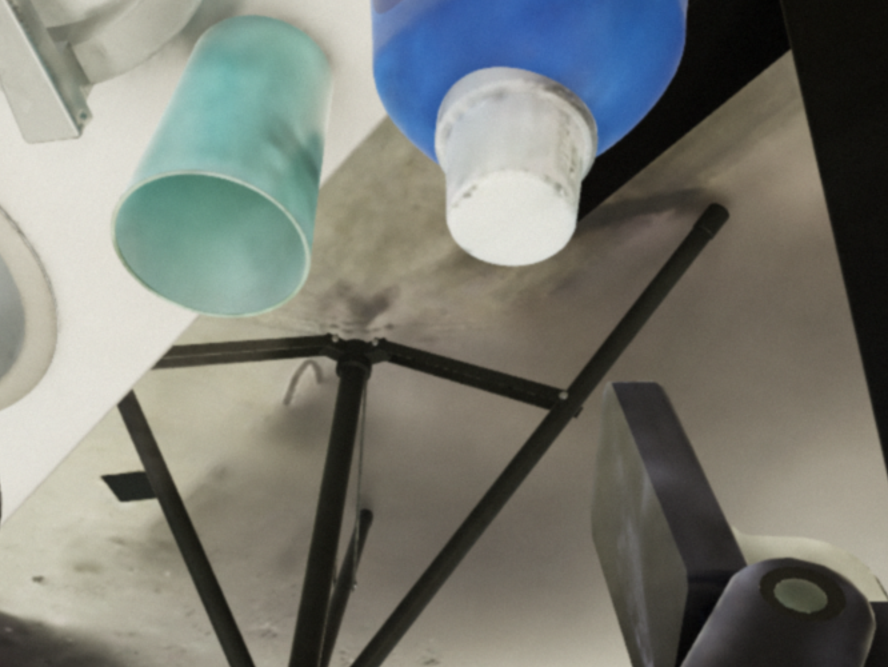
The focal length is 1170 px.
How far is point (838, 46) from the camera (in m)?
0.557
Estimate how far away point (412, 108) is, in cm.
19.3
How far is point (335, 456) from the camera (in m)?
0.938
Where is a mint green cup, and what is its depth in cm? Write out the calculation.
Position in the image: (184, 216)
Edge pixels: (178, 306), (311, 40)
Apparent size = √((311 − 178)² + (306 − 40)²) = 297 px
True size ≈ 7.6 cm
Distance = focal length × true size / apparent size = 1170 × 7.6 / 297 = 29.9 cm
